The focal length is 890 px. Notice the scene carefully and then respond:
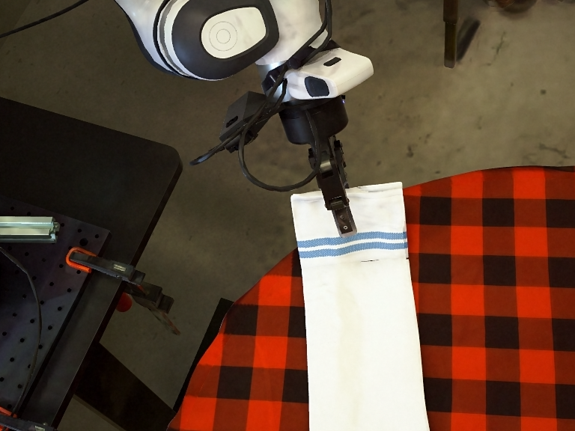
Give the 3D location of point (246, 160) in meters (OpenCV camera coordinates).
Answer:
(-0.096, -0.129, 2.084)

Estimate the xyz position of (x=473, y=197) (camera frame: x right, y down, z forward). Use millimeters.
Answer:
(243, -23, 1150)

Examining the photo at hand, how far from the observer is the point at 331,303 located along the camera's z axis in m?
1.100

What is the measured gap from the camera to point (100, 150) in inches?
47.18

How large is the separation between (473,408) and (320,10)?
4.679 feet

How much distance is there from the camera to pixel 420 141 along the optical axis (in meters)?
2.040

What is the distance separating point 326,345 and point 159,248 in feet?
3.281

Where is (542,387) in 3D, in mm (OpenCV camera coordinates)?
(300, 203, 1033)

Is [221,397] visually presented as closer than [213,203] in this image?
Yes

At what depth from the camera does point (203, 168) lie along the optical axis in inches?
82.35

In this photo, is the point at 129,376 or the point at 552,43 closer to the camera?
the point at 129,376

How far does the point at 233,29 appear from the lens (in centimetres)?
90.6

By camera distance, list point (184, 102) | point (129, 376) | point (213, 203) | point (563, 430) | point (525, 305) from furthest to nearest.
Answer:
point (184, 102), point (213, 203), point (129, 376), point (525, 305), point (563, 430)

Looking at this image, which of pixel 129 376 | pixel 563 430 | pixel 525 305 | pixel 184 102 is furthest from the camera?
pixel 184 102

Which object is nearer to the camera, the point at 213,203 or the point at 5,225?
the point at 5,225

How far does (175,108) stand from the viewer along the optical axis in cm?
217.6

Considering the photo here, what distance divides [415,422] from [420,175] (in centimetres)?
103.9

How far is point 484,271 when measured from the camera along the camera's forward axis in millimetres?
1104

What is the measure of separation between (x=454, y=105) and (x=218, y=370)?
117.0 centimetres

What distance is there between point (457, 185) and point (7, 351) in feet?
1.975

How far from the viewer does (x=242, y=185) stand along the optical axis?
2.057 m

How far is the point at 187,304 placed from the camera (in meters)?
1.948

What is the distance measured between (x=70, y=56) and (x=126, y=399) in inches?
46.00
